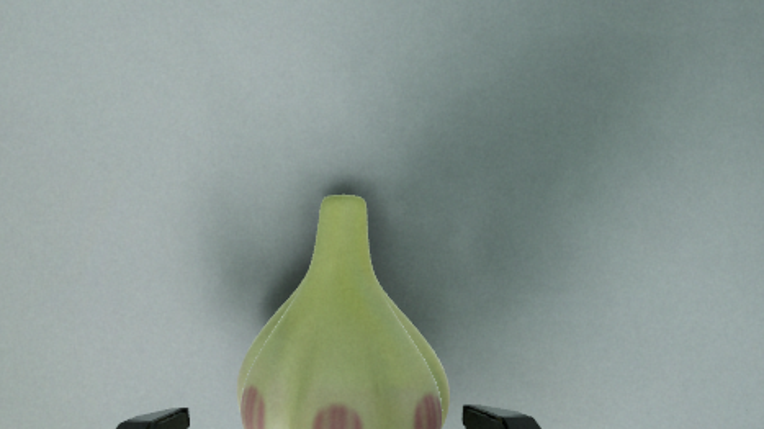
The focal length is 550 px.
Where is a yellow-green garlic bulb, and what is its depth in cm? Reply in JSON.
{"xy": [365, 383], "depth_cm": 13.3}
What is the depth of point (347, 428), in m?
0.128
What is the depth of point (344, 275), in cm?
14.8
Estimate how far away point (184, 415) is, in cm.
14.8
